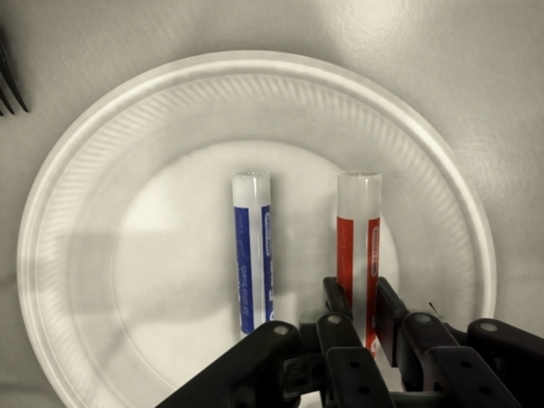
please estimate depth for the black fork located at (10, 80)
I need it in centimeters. 16.8
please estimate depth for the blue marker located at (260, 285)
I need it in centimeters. 17.2
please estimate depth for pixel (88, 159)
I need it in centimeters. 16.0
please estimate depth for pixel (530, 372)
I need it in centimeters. 10.6
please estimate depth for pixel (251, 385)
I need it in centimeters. 9.7
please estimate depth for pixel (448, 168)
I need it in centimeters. 15.0
